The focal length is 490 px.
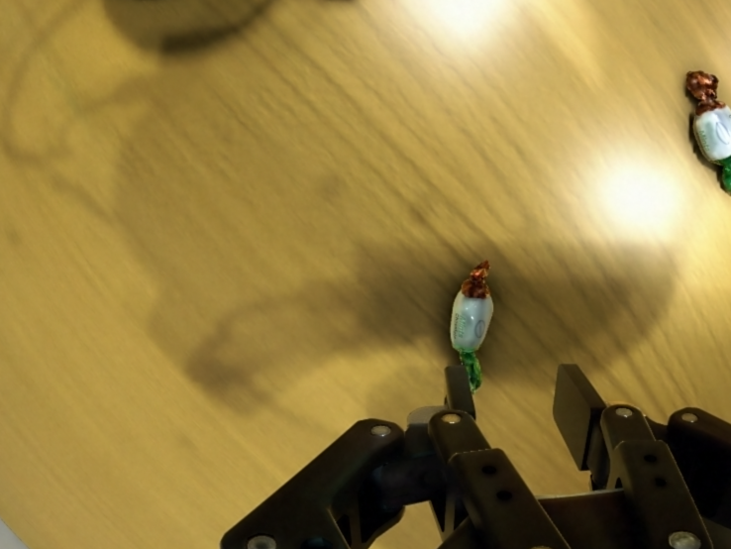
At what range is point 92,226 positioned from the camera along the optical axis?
244 mm

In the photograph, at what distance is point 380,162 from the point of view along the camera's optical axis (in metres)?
0.21

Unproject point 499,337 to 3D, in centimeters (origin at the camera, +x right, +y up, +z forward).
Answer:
(6.1, -2.9, 21.8)

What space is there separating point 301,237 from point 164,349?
0.11 meters

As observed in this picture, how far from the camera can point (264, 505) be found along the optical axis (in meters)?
0.09

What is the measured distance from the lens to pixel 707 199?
181mm

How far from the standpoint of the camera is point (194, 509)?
0.29 metres

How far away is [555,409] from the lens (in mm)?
160

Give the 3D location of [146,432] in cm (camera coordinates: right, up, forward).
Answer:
(-14.0, -9.8, 27.8)

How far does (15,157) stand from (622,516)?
0.34 metres

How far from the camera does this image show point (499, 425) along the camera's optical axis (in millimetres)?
231

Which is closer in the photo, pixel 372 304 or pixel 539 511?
pixel 539 511

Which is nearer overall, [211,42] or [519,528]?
[519,528]

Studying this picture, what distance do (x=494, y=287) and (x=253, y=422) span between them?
5.85 inches

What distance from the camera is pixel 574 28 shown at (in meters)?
0.17

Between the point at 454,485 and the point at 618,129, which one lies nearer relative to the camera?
the point at 454,485

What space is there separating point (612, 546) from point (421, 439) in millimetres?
59
